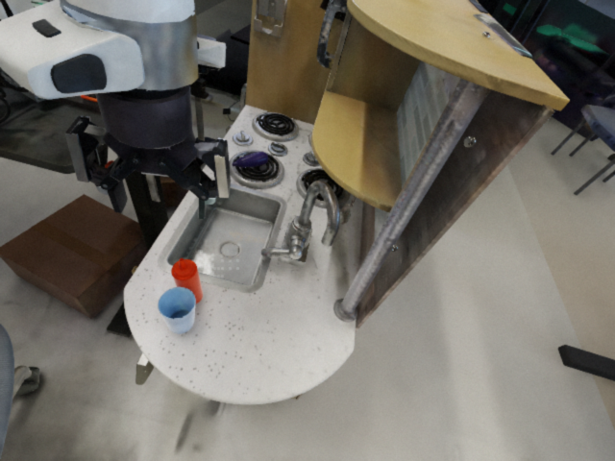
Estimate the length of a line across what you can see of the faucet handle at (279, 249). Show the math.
Physical span: about 7.4 cm
Opposite edges: (262, 249), (302, 249)
Span in the image = 302 - 262 = 40 px
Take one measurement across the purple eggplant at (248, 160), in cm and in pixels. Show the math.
Physical span: about 8.1 cm
Opposite edges: (233, 163), (268, 157)
Span in the image = sqrt((268 - 233)^2 + (163 - 157)^2) = 36 px
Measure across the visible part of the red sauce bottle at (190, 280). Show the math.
Physical span: about 3.3 cm
Opposite edges: (176, 284), (199, 278)
Span in the image = sqrt((199 - 176)^2 + (284 - 278)^2) = 24 px
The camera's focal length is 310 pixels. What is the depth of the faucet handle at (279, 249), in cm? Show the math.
Distance = focal length * physical span / span in the image = 310 * 7.4 / 40 = 57.4 cm
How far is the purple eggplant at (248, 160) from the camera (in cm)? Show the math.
Distance = focal length * physical span / span in the image = 310 * 8.1 / 36 = 69.8 cm
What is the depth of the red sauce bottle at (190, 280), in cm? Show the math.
Distance = focal length * physical span / span in the image = 310 * 3.3 / 24 = 42.6 cm
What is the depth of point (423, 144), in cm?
37.2
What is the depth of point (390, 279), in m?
0.428
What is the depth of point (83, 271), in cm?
91.4
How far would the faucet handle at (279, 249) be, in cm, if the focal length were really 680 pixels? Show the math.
Distance = focal length * physical span / span in the image = 680 * 7.4 / 40 = 125.8 cm
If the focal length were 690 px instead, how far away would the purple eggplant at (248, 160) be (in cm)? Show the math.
Distance = focal length * physical span / span in the image = 690 * 8.1 / 36 = 155.2 cm
